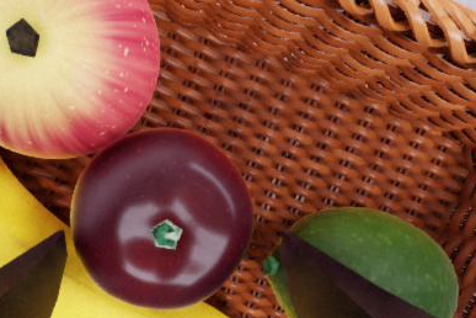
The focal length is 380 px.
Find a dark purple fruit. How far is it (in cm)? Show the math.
Location: (132, 199)
Edge pixels: (70, 219), (254, 219)
Apparent size = 254 - 70 = 184 px
Physical size ≈ 5.9 cm
Distance from the camera = focal length × physical size / apparent size = 380 × 5.9 / 184 = 12.2 cm
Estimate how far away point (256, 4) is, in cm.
13.6
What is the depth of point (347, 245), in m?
0.13
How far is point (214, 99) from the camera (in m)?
0.17
